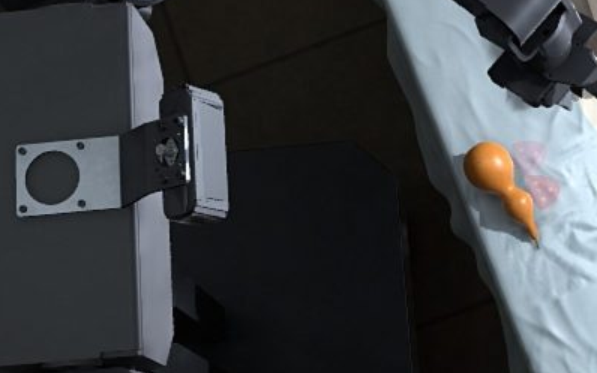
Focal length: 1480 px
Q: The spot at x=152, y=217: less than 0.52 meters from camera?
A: no
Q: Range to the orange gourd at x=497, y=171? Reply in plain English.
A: About 1.59 meters.
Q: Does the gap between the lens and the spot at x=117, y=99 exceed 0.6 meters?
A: yes
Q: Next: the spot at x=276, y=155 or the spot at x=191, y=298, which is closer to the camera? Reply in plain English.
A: The spot at x=191, y=298 is the nearer one.
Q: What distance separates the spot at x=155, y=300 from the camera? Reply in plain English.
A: Maybe 1.08 meters.
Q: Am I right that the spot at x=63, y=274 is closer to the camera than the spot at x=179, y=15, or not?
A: yes
